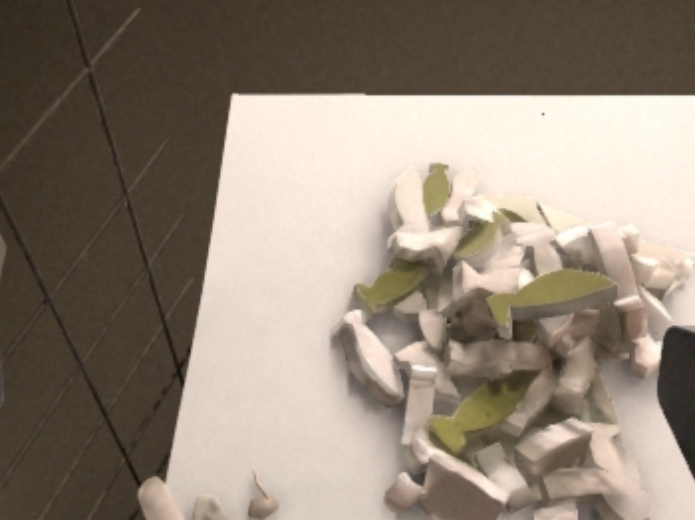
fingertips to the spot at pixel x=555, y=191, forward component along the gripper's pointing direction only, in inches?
16.0 in.
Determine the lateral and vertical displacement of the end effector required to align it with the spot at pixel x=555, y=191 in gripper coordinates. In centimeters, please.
Right by 14.1 cm, down by 4.2 cm.
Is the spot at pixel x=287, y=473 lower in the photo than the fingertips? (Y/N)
Y.
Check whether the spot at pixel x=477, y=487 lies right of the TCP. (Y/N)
Y.
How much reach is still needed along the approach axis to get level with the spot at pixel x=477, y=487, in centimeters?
23.7 cm.
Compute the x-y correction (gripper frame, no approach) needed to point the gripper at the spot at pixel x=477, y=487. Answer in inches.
Right by 2.7 in, down by 5.9 in.
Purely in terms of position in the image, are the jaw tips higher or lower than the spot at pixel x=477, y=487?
Higher.
